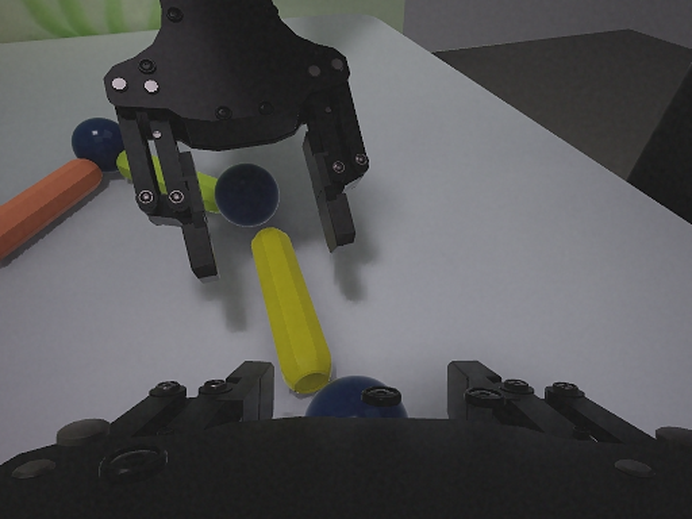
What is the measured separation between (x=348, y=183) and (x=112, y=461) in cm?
13.3

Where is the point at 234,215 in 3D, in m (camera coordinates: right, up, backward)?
(-0.057, 0.022, -0.206)

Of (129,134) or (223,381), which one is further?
(129,134)

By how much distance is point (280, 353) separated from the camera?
0.488 feet

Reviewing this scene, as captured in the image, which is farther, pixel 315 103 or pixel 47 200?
pixel 47 200

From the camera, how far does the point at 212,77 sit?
150 millimetres

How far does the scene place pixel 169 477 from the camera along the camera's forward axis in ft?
0.148

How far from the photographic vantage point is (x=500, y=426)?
6.1 cm

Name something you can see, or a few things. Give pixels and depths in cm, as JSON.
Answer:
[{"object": "orange stick", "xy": [70, 187], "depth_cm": 23.0}, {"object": "yellow stick", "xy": [315, 371], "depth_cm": 14.2}, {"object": "blue ball", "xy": [246, 200], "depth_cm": 20.1}]

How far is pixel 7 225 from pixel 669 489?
26.2 cm

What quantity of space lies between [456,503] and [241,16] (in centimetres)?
17.4

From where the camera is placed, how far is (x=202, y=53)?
0.495ft

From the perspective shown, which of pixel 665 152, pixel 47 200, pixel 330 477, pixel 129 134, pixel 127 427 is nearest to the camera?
pixel 330 477

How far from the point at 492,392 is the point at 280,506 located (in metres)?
0.037

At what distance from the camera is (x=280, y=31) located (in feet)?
0.526

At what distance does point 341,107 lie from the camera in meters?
0.163

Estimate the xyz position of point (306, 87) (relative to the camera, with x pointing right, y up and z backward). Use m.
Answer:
(-0.016, 0.067, -0.158)

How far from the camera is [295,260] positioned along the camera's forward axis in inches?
7.27
